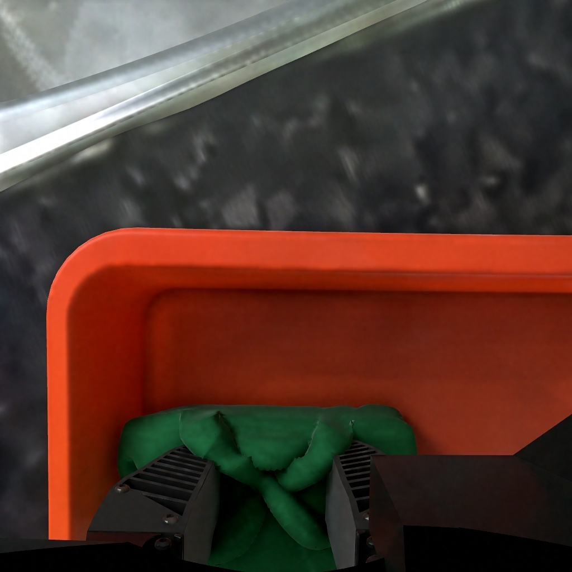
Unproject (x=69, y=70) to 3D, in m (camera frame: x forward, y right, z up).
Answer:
(0.414, -0.149, 0.149)

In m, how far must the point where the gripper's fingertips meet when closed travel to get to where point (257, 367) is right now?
0.05

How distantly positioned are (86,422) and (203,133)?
0.395ft

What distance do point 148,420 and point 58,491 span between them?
0.04 m

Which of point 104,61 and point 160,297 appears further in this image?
point 104,61

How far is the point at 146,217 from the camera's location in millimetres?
244

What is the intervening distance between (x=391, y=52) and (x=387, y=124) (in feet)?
0.10

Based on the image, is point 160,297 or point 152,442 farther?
point 160,297

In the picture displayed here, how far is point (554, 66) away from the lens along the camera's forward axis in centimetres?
24.0

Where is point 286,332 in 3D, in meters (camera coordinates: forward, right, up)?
(0.242, 0.000, -0.019)

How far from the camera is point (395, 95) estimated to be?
0.791 ft

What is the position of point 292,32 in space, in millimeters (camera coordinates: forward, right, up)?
(241, 3, 102)

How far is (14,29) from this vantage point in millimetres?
410

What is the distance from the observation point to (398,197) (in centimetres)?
24.3

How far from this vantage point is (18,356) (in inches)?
9.71

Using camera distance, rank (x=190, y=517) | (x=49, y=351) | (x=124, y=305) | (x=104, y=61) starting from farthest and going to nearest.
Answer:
(x=104, y=61), (x=124, y=305), (x=49, y=351), (x=190, y=517)

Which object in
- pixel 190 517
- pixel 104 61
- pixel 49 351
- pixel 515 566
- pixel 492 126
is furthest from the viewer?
pixel 104 61

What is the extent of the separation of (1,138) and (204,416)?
0.15 meters

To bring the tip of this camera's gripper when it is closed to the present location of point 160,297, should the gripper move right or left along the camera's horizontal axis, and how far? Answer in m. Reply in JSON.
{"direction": "left", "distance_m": 0.046}

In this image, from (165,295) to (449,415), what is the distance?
124 mm

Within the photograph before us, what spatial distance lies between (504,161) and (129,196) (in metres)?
0.15

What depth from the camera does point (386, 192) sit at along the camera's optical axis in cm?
24.2

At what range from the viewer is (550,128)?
24.1 cm

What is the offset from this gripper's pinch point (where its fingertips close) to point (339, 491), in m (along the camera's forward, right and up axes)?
(-0.035, 0.019, 0.005)

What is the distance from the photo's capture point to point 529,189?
24.2 centimetres

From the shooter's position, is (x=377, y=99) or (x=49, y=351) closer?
(x=49, y=351)

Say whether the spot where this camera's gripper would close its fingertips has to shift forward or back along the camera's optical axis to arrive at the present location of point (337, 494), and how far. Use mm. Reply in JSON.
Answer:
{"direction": "back", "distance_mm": 32}
